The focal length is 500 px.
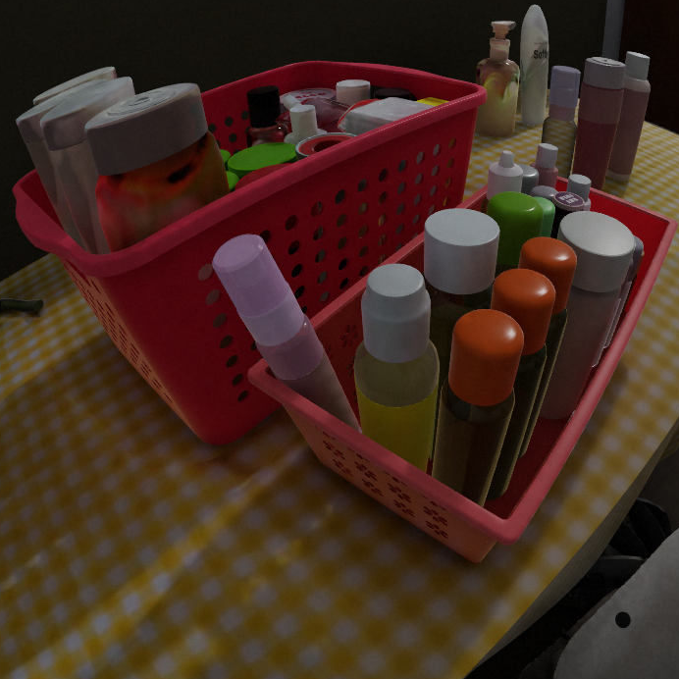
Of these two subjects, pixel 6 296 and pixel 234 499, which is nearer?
pixel 234 499

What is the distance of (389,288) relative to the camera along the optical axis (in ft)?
0.518

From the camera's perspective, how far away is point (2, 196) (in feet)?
1.866

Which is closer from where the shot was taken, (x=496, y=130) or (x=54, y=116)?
(x=54, y=116)

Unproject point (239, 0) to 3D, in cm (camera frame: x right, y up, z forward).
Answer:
(-15.2, 51.4, 62.2)

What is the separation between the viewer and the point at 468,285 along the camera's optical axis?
0.177 metres

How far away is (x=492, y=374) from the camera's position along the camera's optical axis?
140 millimetres

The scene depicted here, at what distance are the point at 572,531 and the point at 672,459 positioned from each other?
0.642 m

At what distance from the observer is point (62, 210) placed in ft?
0.762

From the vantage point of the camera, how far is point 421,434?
7.85 inches

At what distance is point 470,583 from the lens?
0.205 m

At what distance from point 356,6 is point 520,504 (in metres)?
0.864

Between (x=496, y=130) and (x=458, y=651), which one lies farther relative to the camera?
(x=496, y=130)

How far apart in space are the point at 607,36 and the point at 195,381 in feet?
5.272

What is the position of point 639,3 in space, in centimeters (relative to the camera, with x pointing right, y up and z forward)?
(88.3, 104.1, 107.3)

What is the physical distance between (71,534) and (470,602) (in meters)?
0.218

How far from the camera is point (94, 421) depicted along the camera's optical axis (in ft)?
0.987
